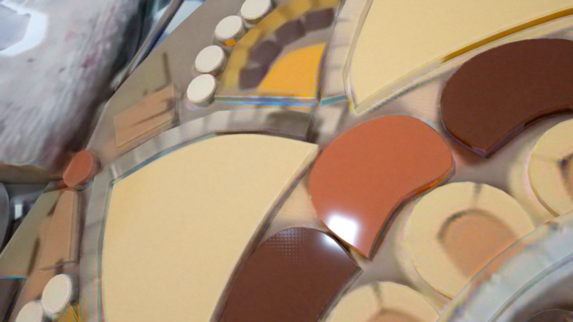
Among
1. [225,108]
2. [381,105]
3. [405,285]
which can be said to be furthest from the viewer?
[225,108]

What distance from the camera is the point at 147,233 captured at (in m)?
0.140

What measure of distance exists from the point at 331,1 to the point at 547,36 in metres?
0.075

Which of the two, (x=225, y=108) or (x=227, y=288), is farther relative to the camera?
(x=225, y=108)

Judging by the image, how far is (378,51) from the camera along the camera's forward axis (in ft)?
0.450

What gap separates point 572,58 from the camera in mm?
114

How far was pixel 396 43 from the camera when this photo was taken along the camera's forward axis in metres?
0.136

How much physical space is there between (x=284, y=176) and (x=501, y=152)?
65 millimetres

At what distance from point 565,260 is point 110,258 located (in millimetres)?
139

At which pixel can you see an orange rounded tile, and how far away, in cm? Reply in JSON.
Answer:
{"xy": [357, 216], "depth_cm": 11.7}

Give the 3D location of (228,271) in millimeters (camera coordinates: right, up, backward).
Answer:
(-18, -35, -124)

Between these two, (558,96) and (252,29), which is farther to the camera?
(252,29)

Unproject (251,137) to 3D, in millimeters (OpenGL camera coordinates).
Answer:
(-12, 8, -141)

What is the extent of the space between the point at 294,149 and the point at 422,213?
1.80 inches

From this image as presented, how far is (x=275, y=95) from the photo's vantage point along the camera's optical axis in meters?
0.146

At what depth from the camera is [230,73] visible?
158mm

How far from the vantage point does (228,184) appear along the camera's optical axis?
0.448 ft

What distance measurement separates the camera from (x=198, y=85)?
16.0 cm

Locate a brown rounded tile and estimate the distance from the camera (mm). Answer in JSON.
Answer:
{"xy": [510, 87], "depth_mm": 116}
